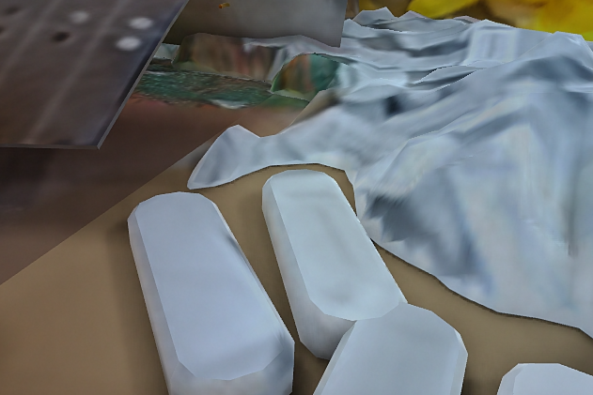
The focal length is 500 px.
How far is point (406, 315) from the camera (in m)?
0.083
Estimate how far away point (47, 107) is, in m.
0.109
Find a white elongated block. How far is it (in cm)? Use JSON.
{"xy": [333, 271], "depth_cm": 9.2}
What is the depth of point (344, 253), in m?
0.097
